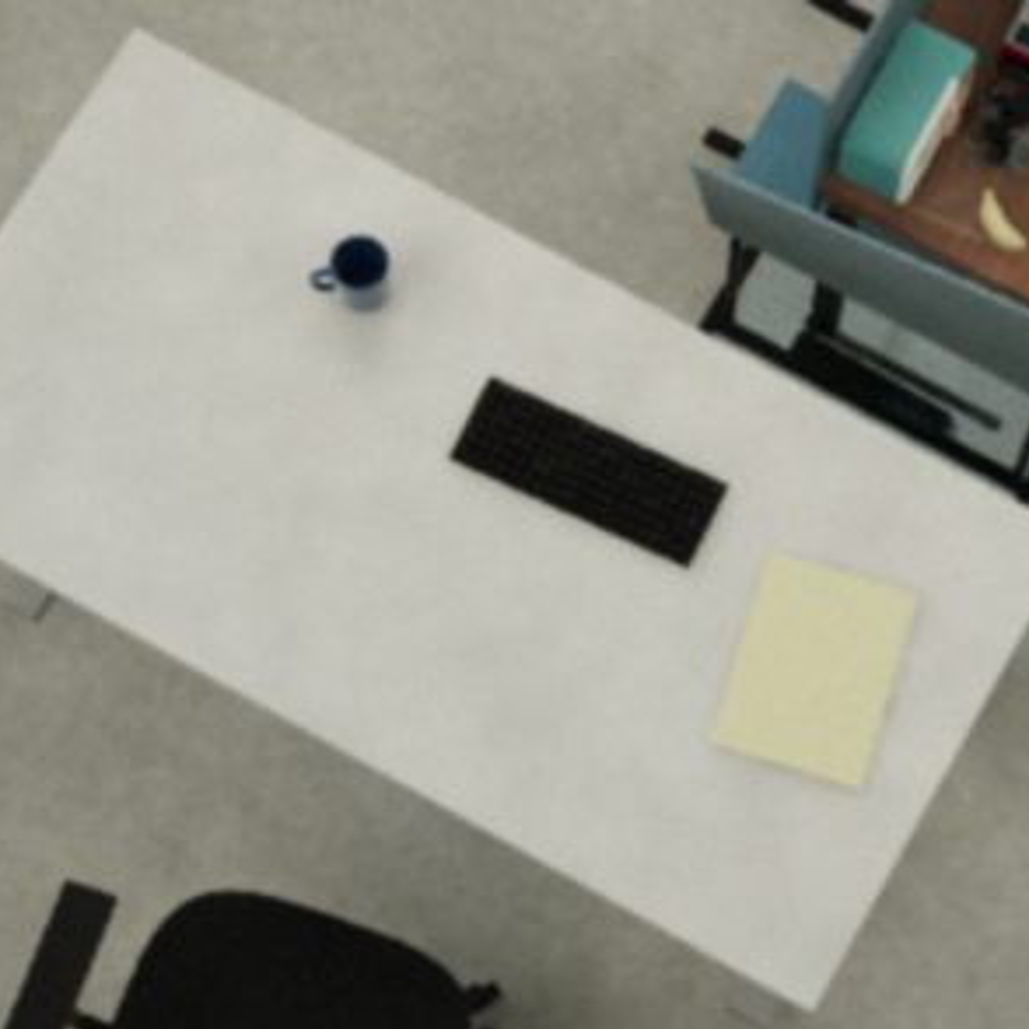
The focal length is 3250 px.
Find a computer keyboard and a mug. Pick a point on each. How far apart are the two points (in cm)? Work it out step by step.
Computer keyboard: pixel (614, 498), depth ≈ 438.0 cm
Mug: pixel (358, 285), depth ≈ 446.1 cm
Gap in the image plane ≈ 46.2 cm
Depth gap = 446.1 − 438.0 = 8.1 cm
Distance = √(gap in the image plane² + depth gap²) = √(46.2² + 8.1²) = 46.9 cm
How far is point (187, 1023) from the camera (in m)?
4.437
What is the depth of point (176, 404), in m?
4.414
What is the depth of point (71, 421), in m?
4.403
